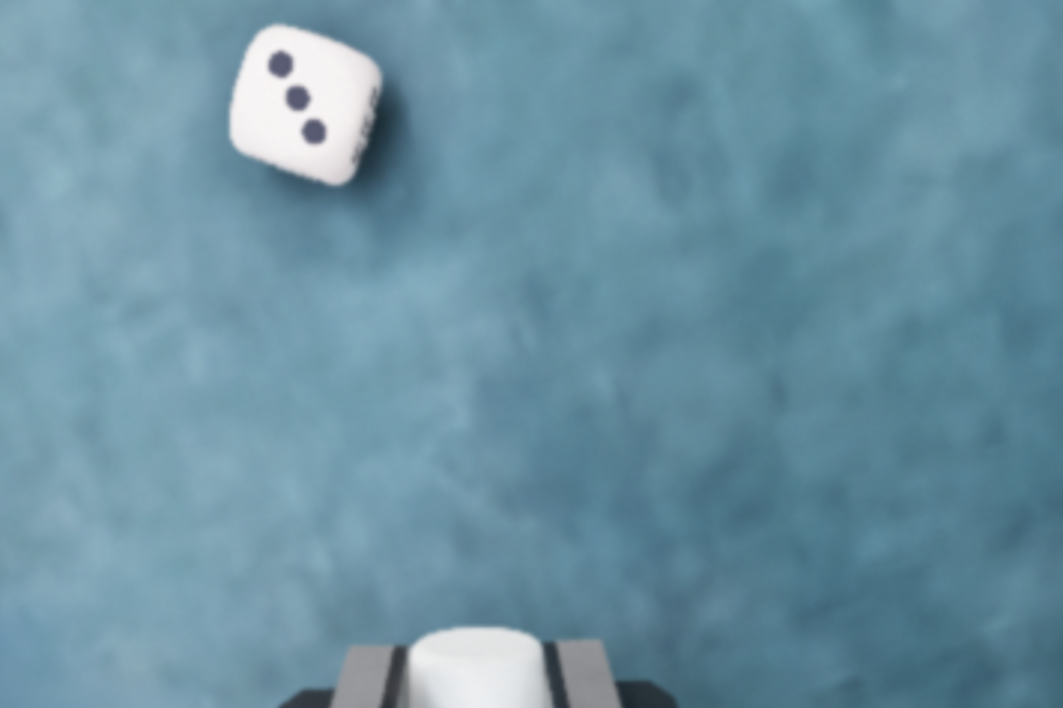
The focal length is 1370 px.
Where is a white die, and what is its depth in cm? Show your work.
Pixel: (273, 120)
Edges: (236, 81), (369, 125)
Apparent size = sqrt((369 - 236)**2 + (125 - 81)**2) = 140 px
Real size ~ 1.9 cm
Depth = focal length * real size / apparent size = 1370 * 1.9 / 140 = 18.6 cm
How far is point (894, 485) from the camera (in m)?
0.214
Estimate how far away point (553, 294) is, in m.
0.209
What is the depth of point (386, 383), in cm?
21.2
